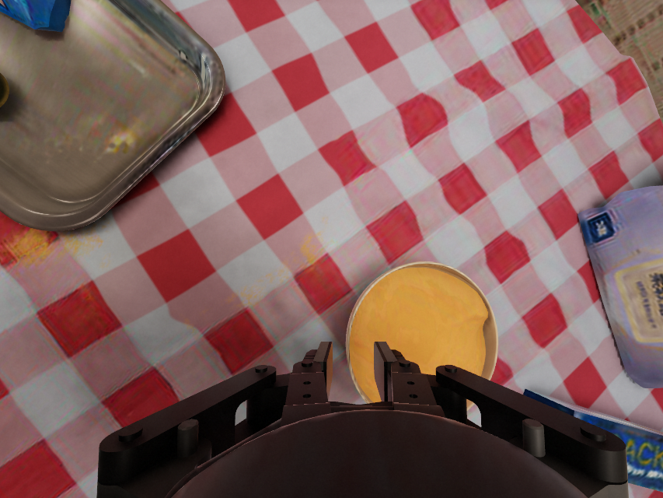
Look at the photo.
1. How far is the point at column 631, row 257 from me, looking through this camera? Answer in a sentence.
The point at column 631, row 257 lies at roughly 26.5 cm from the camera.
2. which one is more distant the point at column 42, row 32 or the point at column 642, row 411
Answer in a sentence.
Ranking the point at column 42, row 32 and the point at column 642, row 411 by depth, the farther comes out as the point at column 642, row 411.
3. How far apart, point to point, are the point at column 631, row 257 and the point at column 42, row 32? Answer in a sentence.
As the crow flies, the point at column 631, row 257 to the point at column 42, row 32 is 57.2 cm.
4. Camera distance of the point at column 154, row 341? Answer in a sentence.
Looking through the camera, the point at column 154, row 341 is about 22.6 cm away.
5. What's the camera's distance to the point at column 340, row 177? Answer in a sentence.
The estimated depth of the point at column 340, row 177 from the camera is 25.5 cm.
